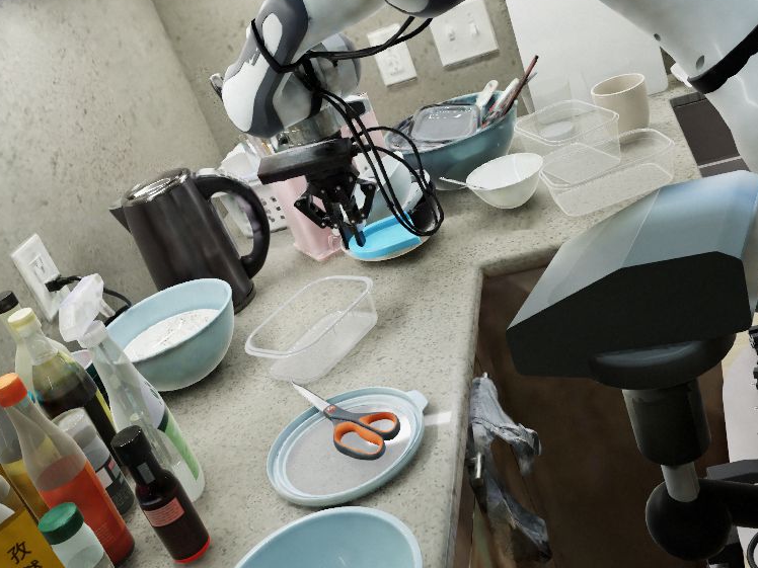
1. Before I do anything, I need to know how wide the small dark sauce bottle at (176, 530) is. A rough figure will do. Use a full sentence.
The width of the small dark sauce bottle at (176, 530) is 2in.
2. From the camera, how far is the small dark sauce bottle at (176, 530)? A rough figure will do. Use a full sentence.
The scene depth at the small dark sauce bottle at (176, 530) is 35in.
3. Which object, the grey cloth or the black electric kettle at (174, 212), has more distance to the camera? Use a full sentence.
Between the black electric kettle at (174, 212) and the grey cloth, the one that lies farther from the camera is the black electric kettle.
